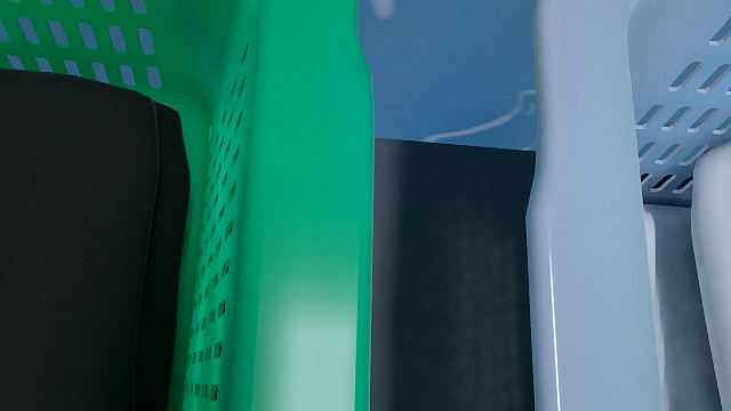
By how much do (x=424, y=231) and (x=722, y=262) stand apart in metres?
0.086

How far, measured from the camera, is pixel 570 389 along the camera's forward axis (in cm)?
9.5

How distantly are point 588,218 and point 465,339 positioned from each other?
108 mm

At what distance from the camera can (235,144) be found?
12.5 cm

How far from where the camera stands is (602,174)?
4.13 inches

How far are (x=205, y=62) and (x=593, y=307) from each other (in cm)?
13.1

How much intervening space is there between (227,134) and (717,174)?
0.128 meters

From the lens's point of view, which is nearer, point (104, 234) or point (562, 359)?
point (562, 359)

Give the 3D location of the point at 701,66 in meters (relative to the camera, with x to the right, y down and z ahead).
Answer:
(0.079, -0.033, 0.152)

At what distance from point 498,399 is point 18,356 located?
13.3 cm

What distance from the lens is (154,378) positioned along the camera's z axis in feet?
0.514

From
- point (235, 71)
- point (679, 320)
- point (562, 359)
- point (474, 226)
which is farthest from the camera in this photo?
point (474, 226)

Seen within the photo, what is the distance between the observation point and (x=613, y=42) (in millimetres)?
112

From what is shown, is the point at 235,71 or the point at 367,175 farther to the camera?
the point at 235,71

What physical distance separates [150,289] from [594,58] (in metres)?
0.115

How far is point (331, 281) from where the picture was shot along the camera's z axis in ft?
0.320

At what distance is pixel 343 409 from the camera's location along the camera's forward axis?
92 mm

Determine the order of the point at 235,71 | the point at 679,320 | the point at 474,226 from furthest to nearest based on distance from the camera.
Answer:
the point at 474,226 → the point at 679,320 → the point at 235,71

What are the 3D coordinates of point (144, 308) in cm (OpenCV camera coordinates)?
(-5.4, 2.5, 15.9)

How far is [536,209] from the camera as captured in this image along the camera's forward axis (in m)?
0.103

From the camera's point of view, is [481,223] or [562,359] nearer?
[562,359]

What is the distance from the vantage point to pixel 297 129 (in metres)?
0.104

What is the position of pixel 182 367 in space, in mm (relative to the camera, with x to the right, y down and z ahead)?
(-52, 46, 182)
